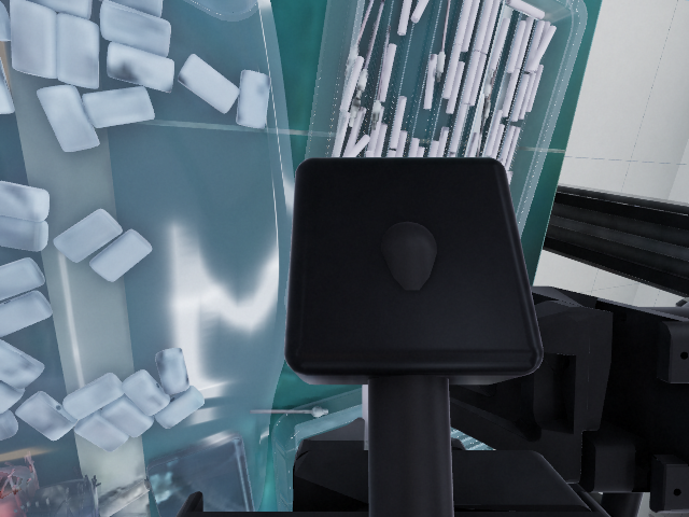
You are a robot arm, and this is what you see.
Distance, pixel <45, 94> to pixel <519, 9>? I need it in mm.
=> Roughly 331 mm in a straight line.
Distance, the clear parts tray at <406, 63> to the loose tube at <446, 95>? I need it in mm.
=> Roughly 42 mm in a straight line.
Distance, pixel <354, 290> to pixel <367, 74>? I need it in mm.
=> Roughly 244 mm in a straight line.
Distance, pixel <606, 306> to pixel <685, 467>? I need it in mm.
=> Roughly 61 mm in a straight line.
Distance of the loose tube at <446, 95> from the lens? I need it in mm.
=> 300 mm.
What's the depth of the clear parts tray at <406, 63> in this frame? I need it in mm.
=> Its depth is about 283 mm.
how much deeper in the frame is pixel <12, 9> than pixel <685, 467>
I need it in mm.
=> Just about 59 mm.
